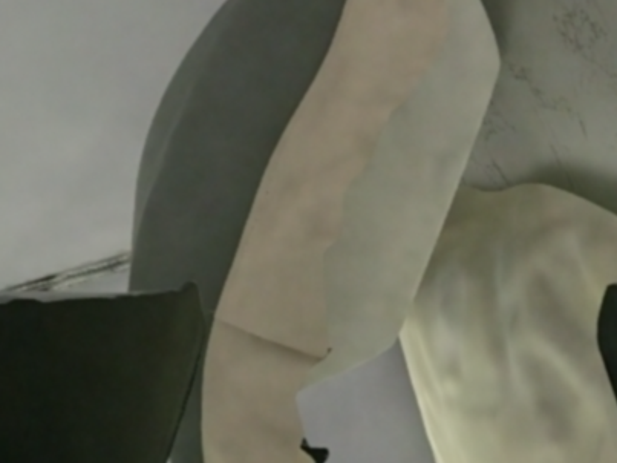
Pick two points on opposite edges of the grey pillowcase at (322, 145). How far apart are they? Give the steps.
Physical span ≈ 15.3 cm
Opposite edges: (168, 85), (452, 196)
Span in pixels = √((452 − 168)² + (196 − 85)²) = 305 px
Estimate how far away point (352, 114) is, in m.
0.198
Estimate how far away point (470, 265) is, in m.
0.433
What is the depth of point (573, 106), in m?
0.329
